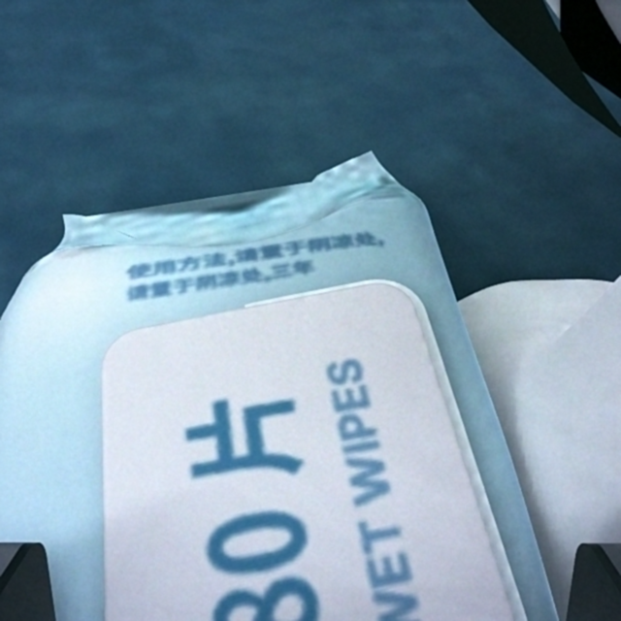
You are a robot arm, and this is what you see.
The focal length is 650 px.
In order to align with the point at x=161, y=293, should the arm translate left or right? From what I can see, left.
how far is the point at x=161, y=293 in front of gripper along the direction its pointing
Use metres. Roughly 0.06 m.
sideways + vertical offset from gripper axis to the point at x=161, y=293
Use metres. Move 0.03 m to the left and 0.03 m up.
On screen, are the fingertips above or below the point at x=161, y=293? In the photo, the fingertips are below the point at x=161, y=293.
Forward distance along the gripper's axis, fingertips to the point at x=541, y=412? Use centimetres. Approx. 3 cm.
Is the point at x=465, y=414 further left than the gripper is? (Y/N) N
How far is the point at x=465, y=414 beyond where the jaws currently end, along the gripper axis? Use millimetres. Still 33 mm.
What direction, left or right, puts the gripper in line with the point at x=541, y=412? Right, that's it.
